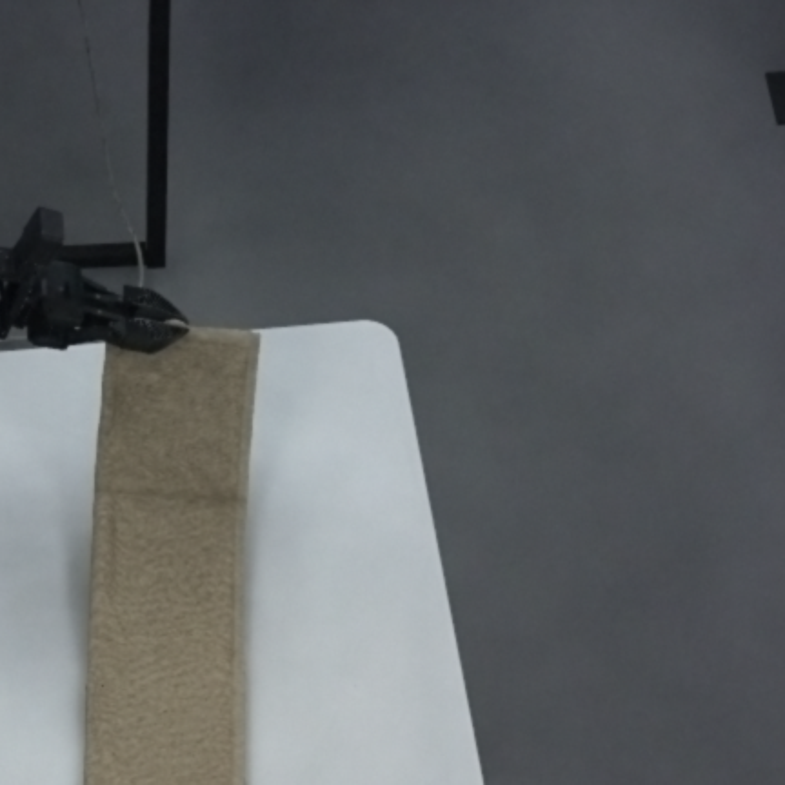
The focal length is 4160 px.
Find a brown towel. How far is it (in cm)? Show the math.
Position in the image: (139, 567)
Edges: (91, 551), (243, 556)
Size in pixels = √((243 − 91)² + (556 − 551)²) = 152 px
Real size ≈ 16.6 cm
Depth = focal length × real size ÷ size in pixels = 4160 × 16.6 ÷ 152 = 454.3 cm
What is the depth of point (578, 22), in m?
6.153
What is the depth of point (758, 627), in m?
5.477
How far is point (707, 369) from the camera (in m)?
5.747
